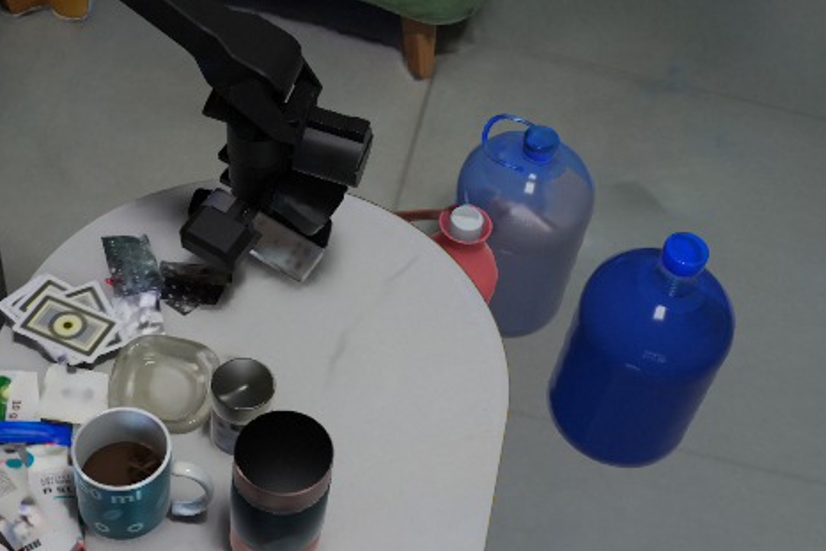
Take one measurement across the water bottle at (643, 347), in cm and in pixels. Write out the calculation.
True span ~ 20.5 cm
Edge pixels: (574, 310), (712, 384)
Apparent span = sqrt((712 - 574)**2 + (384 - 310)**2) = 157 px
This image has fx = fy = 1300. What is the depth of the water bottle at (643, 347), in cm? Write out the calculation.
Depth = focal length * true span / apparent span = 1300 * 20.5 / 157 = 169.7 cm
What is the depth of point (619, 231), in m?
2.12
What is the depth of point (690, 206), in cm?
219.0
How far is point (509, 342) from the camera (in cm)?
193.6
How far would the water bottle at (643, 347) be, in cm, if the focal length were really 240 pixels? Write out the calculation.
Depth = focal length * true span / apparent span = 240 * 20.5 / 157 = 31.3 cm
